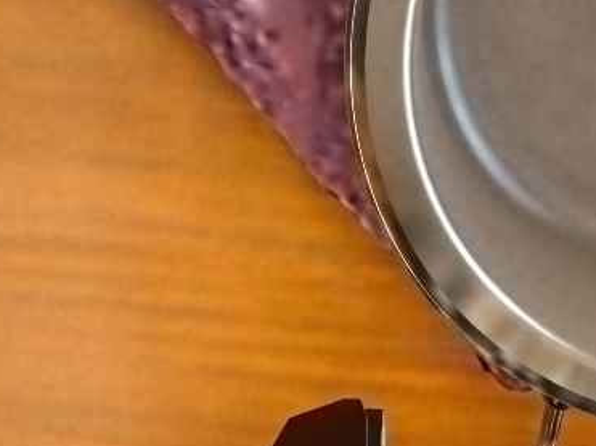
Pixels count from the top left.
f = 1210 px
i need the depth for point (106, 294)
20.9 centimetres
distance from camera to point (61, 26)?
19.0 centimetres
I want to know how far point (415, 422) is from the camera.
21.3 centimetres
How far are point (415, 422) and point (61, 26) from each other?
8.9 centimetres
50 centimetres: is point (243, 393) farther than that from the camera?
no
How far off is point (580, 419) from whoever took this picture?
20.9 centimetres
